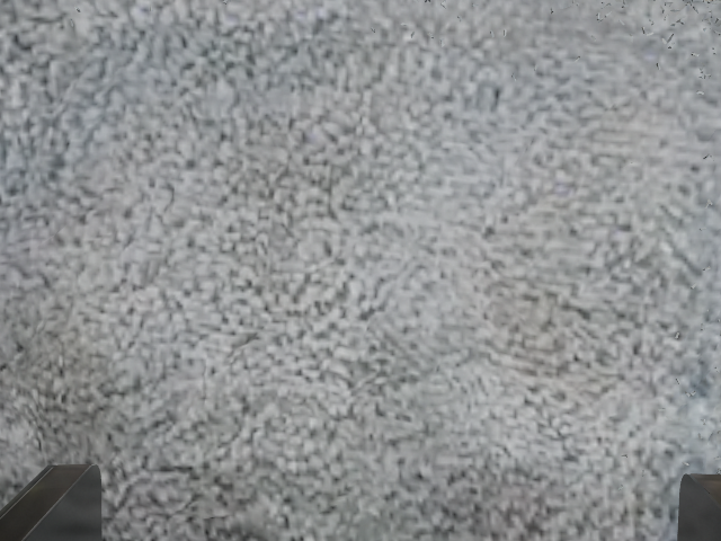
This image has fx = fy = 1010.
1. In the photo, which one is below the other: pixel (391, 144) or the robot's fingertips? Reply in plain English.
In the photo, the robot's fingertips are below pixel (391, 144).
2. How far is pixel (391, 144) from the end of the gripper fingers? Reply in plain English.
About 6.6 cm from pixel (391, 144).
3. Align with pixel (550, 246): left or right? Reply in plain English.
Should be right.
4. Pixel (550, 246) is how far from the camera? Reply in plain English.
Close to 19.1 cm.
